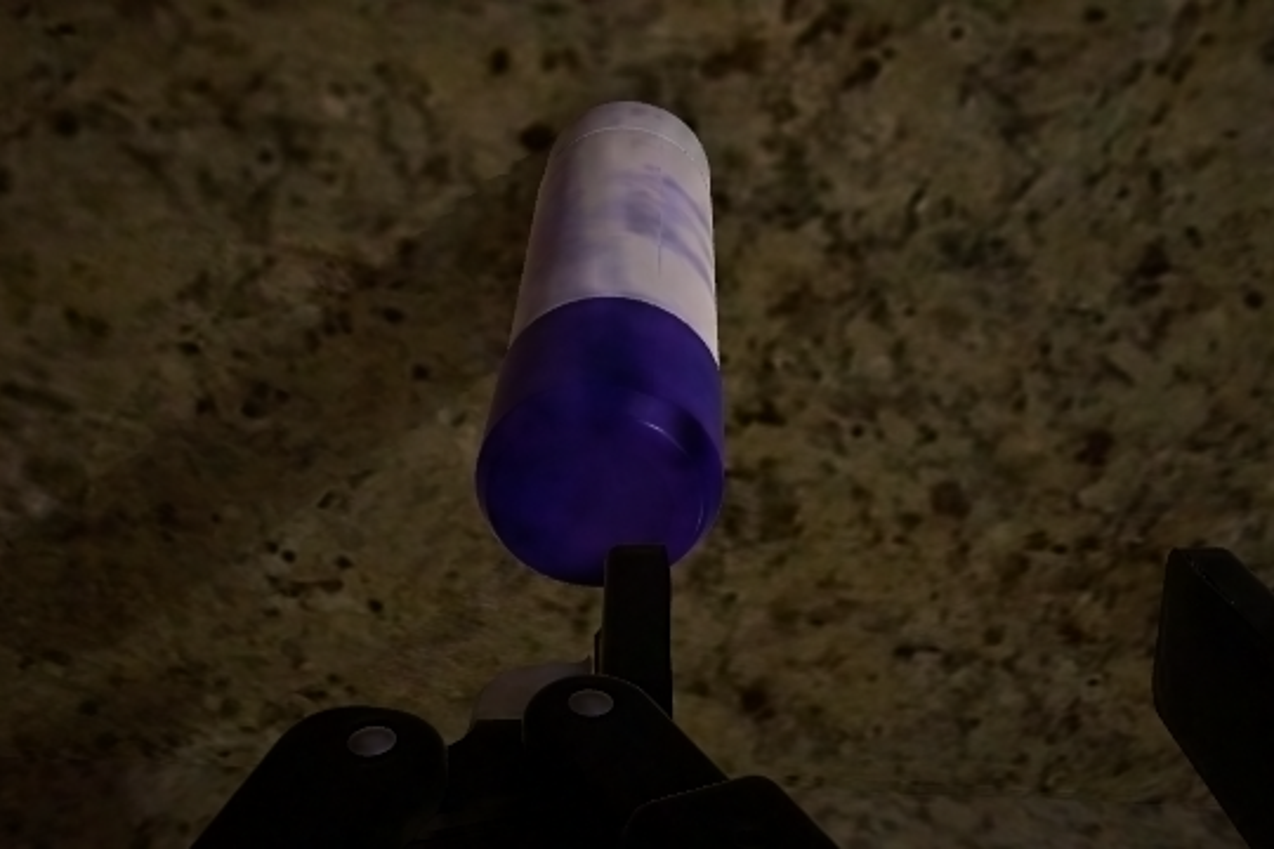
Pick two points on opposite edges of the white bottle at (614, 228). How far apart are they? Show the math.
True size ≈ 3.3 cm
Edge pixels: (533, 221), (711, 237)
Size in pixels = sqrt((711 - 533)^2 + (237 - 221)^2) = 179 px
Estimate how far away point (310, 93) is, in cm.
28.3
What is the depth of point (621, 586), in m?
0.150
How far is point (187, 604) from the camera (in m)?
0.363
